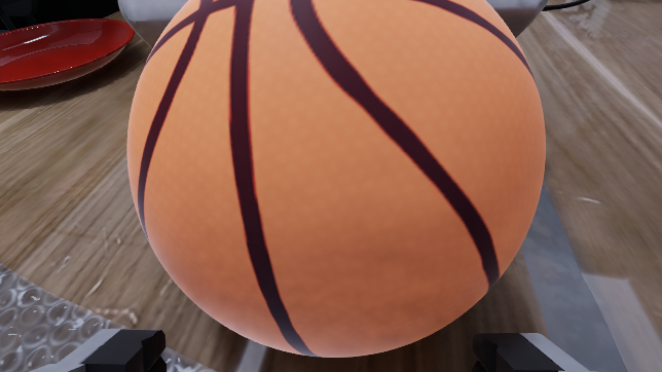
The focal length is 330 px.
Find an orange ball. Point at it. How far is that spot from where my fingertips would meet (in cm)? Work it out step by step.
Where the fingertips would meet: at (316, 354), depth ≈ 8.5 cm
Orange ball: at (313, 79), depth ≈ 5.1 cm
Ahead = object depth - fingertip depth = 5.1 - 8.5 = -3.4 cm
Right of the fingertips ≈ -0.2 cm
Down from the fingertips ≈ -6.1 cm
Distance = √(ahead² + right² + down²) = √((-3.4)² + (-0.2)² + (-6.1)²) = 7.0 cm
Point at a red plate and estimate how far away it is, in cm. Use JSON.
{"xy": [19, 57], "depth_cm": 33.9}
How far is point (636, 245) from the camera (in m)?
0.146
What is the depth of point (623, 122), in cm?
21.6
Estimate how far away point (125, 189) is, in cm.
18.8
